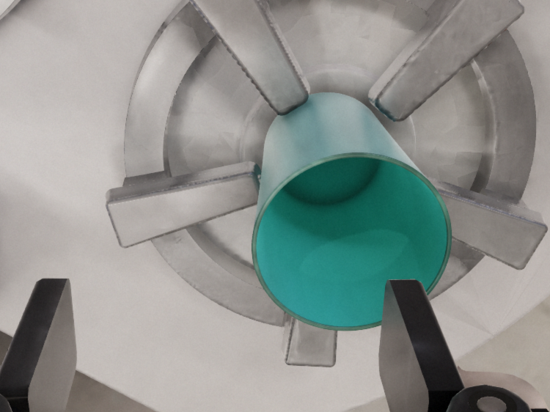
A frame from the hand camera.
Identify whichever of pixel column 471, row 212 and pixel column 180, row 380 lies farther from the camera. pixel column 180, row 380
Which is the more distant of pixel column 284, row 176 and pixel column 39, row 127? pixel column 39, row 127
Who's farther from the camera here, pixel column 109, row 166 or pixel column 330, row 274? pixel column 109, row 166
